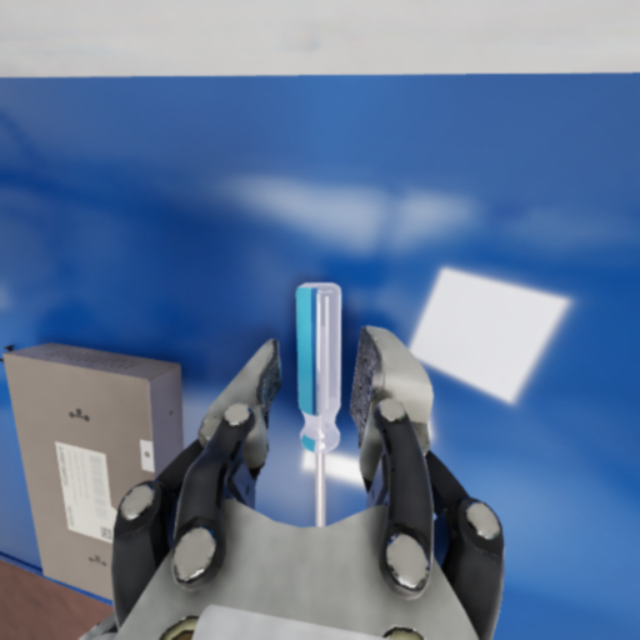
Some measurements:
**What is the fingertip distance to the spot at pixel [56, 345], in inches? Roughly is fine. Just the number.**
7

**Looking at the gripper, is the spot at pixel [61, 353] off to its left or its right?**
left

